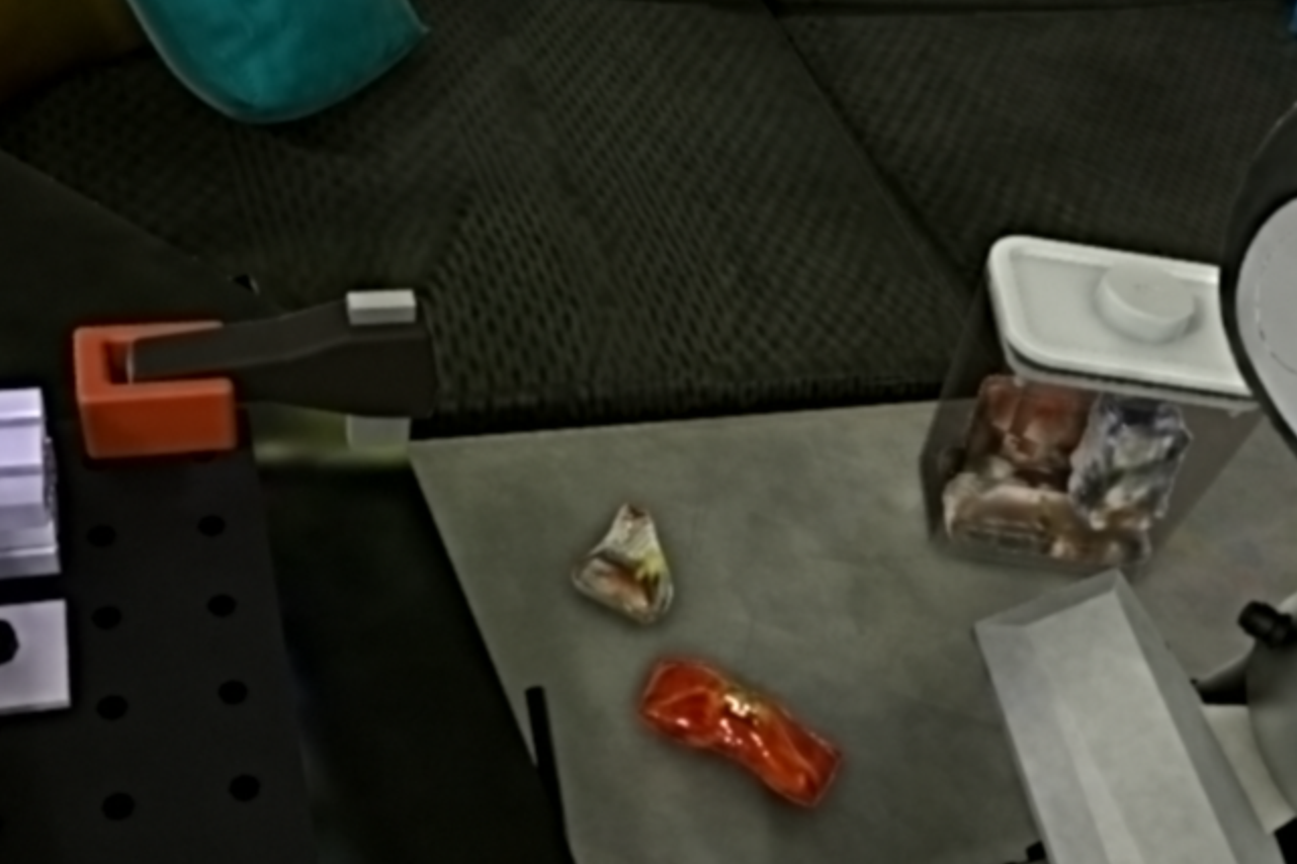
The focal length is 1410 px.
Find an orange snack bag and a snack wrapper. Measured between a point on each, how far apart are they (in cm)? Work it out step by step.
Orange snack bag: pixel (755, 725), depth: about 70.5 cm
Snack wrapper: pixel (622, 557), depth: about 76.9 cm
Offset across the image: about 11.0 cm
Depth offset = 76.9 - 70.5 = 6.4 cm
Distance = sqrt(offset across the image^2 + depth offset^2) = sqrt(11.0^2 + 6.4^2) = 12.7 cm
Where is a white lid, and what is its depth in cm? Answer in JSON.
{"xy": [1140, 322], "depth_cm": 73.6}
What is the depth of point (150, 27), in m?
0.906
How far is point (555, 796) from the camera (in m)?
0.394
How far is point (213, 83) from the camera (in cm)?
89.8
